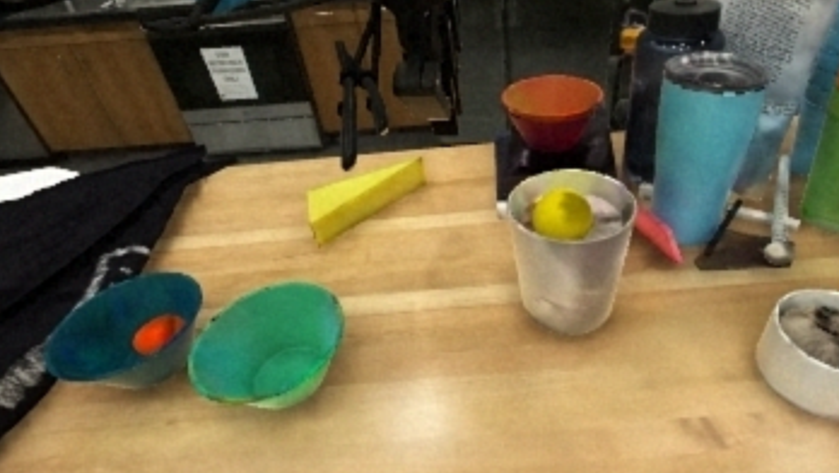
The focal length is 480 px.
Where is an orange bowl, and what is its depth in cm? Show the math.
Position in the image: (562, 100)
Edges: (502, 97), (602, 97)
Apparent span = 602 - 502 = 100 px
Physical span ~ 12.2 cm
Depth = focal length * physical span / apparent span = 480 * 12.2 / 100 = 58.6 cm
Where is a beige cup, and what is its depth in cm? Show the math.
Position in the image: (582, 300)
Edges: (571, 168), (571, 335)
Apparent span = 335 - 168 = 167 px
Physical span ~ 14.6 cm
Depth = focal length * physical span / apparent span = 480 * 14.6 / 167 = 42.0 cm
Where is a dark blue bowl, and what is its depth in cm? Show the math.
Position in the image: (90, 326)
Edges: (55, 330), (194, 330)
Apparent span = 194 - 55 = 139 px
Physical span ~ 12.1 cm
Depth = focal length * physical span / apparent span = 480 * 12.1 / 139 = 41.8 cm
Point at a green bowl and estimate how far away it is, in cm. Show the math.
Position in the image: (232, 360)
Edges: (193, 345), (337, 345)
Apparent span = 337 - 193 = 144 px
Physical span ~ 11.3 cm
Depth = focal length * physical span / apparent span = 480 * 11.3 / 144 = 37.7 cm
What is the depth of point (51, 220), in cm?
61.4
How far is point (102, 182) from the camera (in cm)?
68.9
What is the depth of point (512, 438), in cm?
36.4
